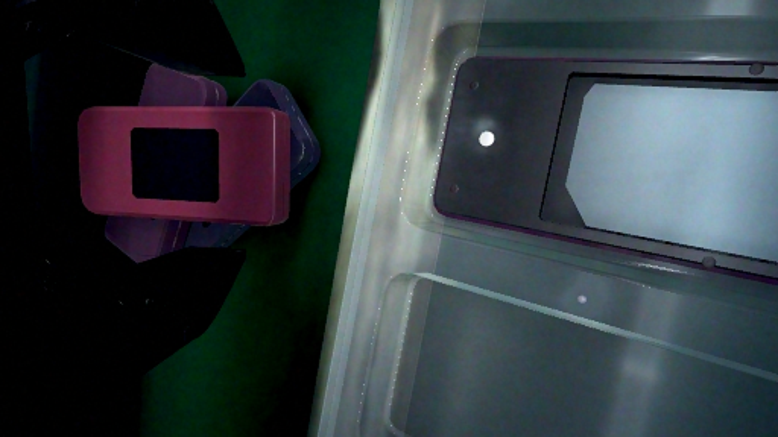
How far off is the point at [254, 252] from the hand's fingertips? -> approx. 6.4cm
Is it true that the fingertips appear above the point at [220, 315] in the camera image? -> yes
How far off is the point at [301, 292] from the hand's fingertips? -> approx. 7.5cm
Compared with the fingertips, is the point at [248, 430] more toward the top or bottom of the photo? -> bottom
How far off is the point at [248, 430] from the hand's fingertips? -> approx. 15.2cm
